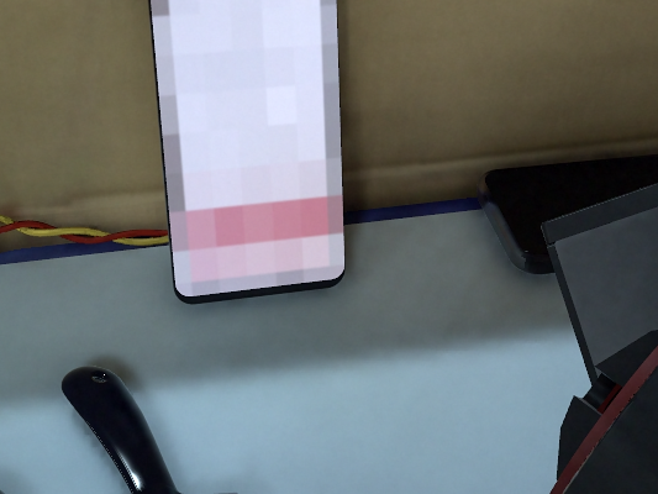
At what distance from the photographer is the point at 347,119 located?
1.762 ft

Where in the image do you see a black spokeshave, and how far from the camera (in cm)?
(143,476), 41.1 cm

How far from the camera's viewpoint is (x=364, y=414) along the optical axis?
0.456 meters

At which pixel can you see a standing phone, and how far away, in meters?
(236, 204), 0.486 meters

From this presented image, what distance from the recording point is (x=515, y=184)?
0.566 m

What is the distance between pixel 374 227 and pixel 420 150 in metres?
0.047

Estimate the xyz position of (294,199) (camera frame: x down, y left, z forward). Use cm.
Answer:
(-2.1, 1.5, 49.1)

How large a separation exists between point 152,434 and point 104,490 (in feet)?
0.093

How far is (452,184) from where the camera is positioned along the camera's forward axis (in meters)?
0.575

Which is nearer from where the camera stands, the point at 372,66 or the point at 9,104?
the point at 9,104

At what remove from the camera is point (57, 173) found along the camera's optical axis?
0.516 metres

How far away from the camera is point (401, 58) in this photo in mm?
522

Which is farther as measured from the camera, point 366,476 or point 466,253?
point 466,253

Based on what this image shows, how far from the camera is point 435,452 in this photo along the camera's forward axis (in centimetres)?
44.3

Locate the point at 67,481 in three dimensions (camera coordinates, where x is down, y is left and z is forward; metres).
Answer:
(0.089, 0.100, 0.423)

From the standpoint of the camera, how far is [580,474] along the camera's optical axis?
0.114m

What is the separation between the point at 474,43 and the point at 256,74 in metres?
0.118

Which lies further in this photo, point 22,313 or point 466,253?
point 466,253

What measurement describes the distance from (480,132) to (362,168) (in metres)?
0.063
